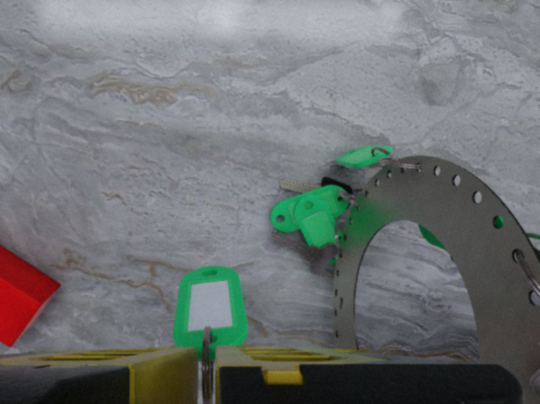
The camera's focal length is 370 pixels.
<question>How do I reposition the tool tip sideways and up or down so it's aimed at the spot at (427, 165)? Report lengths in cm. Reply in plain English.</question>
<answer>8.4 cm right and 5.5 cm up in the gripper frame.</answer>
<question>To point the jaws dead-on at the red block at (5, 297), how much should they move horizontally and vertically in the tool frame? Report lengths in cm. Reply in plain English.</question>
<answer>To center the red block at (5, 297) on the tool axis, the gripper moves 11.5 cm left and 1.2 cm down.</answer>
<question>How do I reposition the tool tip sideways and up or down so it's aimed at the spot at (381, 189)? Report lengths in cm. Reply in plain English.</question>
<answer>8.0 cm right and 4.6 cm up in the gripper frame.</answer>
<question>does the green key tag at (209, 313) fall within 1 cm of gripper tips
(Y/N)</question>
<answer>N</answer>
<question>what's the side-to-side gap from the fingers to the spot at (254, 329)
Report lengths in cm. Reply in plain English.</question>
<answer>Approximately 2.3 cm right.</answer>
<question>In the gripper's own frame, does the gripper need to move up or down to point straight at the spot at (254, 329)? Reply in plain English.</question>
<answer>In the gripper frame, the vertical direction toward the spot at (254, 329) is down.</answer>
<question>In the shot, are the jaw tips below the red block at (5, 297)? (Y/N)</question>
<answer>Y.</answer>
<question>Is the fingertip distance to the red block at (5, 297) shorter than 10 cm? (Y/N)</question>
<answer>N</answer>
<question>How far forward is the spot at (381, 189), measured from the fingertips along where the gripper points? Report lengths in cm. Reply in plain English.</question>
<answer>That'd be 8.7 cm.</answer>
